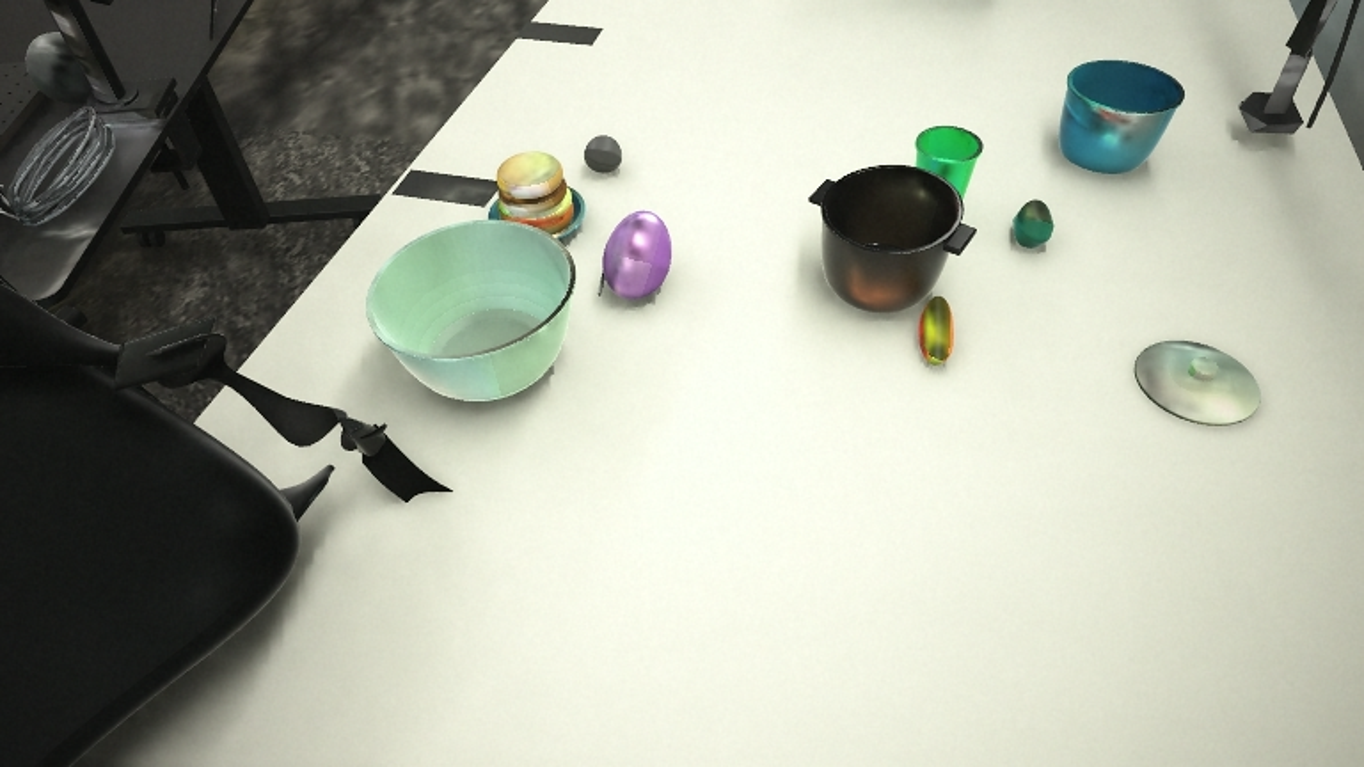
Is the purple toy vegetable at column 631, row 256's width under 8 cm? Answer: Yes.
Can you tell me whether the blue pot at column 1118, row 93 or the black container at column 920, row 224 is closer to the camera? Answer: The black container.
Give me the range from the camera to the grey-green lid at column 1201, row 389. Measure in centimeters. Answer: 67.8 cm.
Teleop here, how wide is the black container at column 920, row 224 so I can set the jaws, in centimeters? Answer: 11.6 cm.
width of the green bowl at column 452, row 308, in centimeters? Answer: 16.0 cm.
